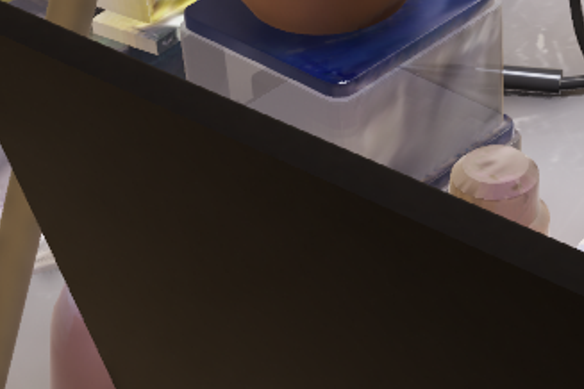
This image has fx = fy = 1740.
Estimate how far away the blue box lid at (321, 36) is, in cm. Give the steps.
True size: about 7.8 cm
Opposite edges: (226, 48), (476, 17)
Apparent size = sqrt((476 - 226)^2 + (48 - 17)^2) = 252 px
Depth = focal length * true size / apparent size = 1740 * 7.8 / 252 = 53.9 cm
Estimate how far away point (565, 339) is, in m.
0.200
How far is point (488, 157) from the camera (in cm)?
47.7
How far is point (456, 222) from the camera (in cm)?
20.2
